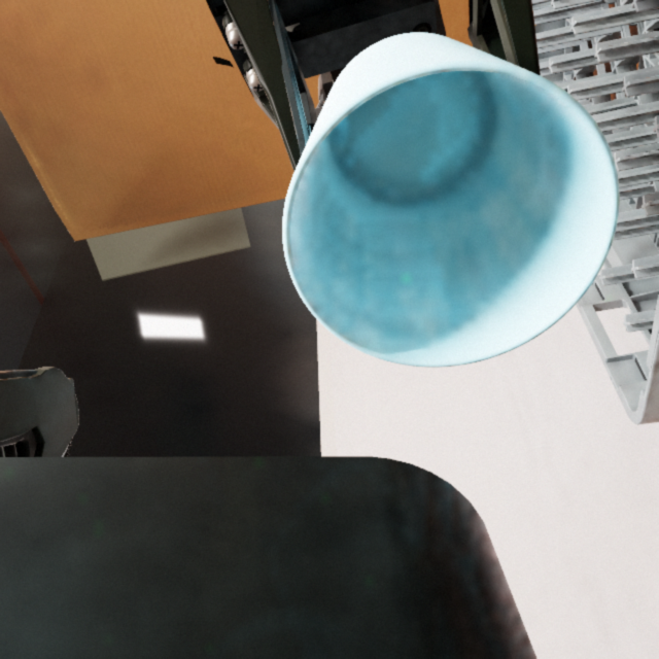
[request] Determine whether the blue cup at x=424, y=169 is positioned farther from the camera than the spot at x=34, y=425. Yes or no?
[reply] Yes.
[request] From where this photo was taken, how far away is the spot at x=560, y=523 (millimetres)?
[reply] 583
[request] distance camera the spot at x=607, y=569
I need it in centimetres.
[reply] 54.6
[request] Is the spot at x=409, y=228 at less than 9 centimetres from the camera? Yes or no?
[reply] No.
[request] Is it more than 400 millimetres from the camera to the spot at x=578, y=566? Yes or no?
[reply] Yes.
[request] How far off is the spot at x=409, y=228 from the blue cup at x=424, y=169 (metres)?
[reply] 0.023
